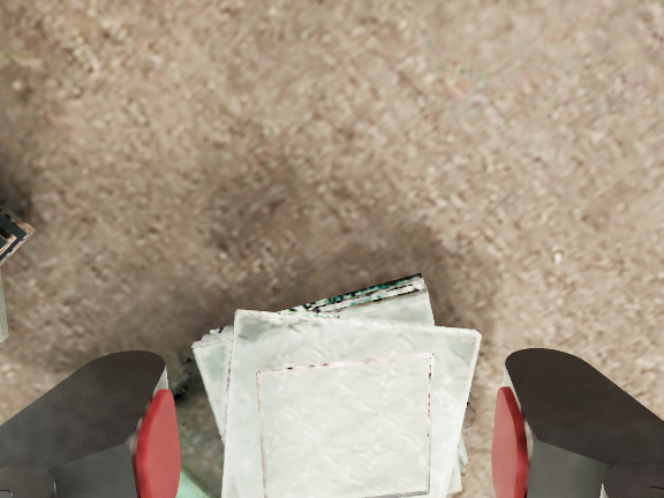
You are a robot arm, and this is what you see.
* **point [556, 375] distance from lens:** 15.3 centimeters.
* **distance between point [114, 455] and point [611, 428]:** 11.8 centimeters.
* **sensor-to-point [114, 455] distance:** 12.8 centimeters.
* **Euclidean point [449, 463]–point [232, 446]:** 8.6 centimeters.
